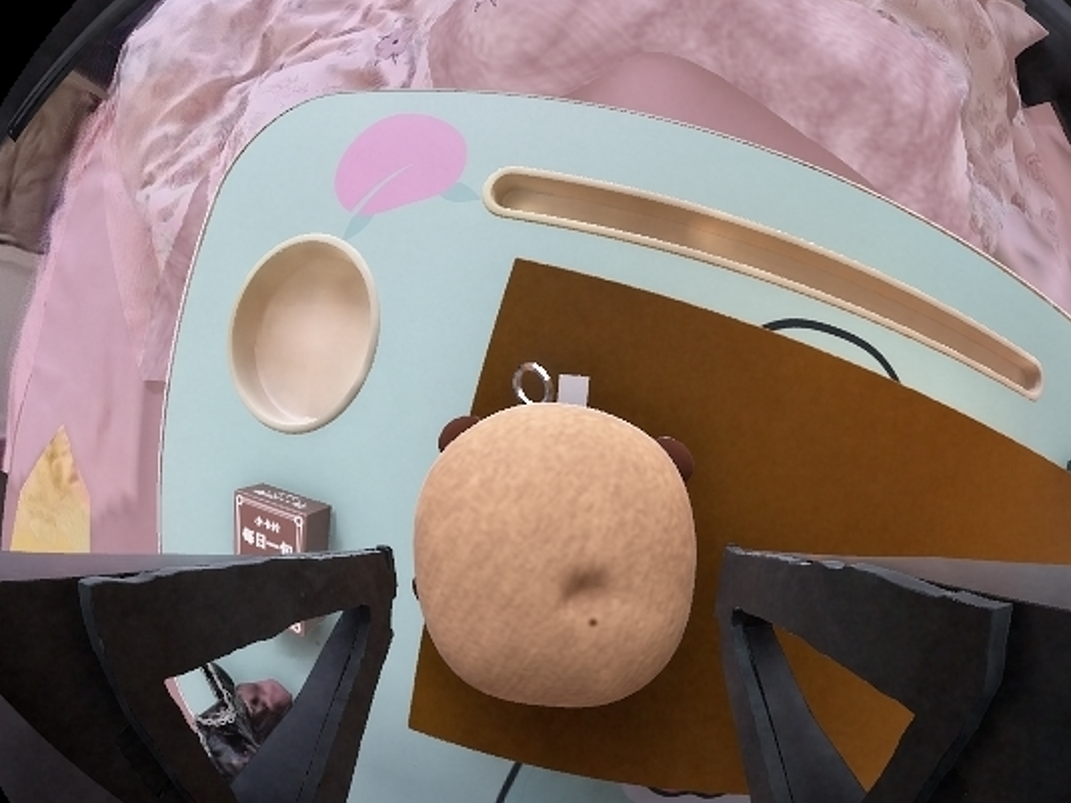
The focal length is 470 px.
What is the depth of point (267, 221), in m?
0.165
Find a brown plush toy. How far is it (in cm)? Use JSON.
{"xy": [537, 573], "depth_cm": 6.7}
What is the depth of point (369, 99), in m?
0.160
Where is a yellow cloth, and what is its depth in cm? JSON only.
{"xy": [63, 501], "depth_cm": 36.1}
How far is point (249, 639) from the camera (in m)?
0.041
